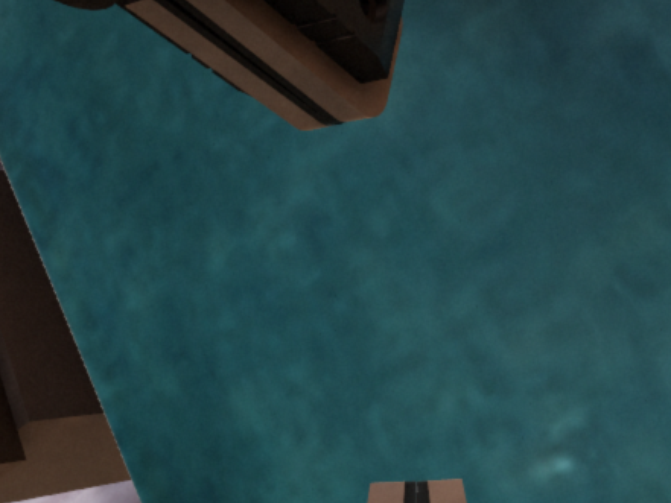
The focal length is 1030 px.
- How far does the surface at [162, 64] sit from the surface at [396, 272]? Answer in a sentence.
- As the crow flies, the surface at [396, 272] to the surface at [162, 64] is 15.1 centimetres.
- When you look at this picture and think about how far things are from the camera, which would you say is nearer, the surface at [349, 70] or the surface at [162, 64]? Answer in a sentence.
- Of the surface at [349, 70] and the surface at [162, 64], the shallower in depth is the surface at [349, 70].
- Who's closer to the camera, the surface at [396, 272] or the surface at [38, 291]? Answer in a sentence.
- Weighing the surface at [396, 272] against the surface at [38, 291] for camera distance, the nearer is the surface at [396, 272].
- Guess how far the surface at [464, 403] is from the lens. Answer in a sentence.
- In camera coordinates, the surface at [464, 403] has a depth of 35.9 centimetres.
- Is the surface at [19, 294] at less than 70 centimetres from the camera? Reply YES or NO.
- YES
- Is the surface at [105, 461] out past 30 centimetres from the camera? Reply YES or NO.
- YES
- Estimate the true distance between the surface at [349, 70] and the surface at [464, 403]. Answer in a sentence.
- The vector from the surface at [349, 70] to the surface at [464, 403] has a length of 22.9 centimetres.
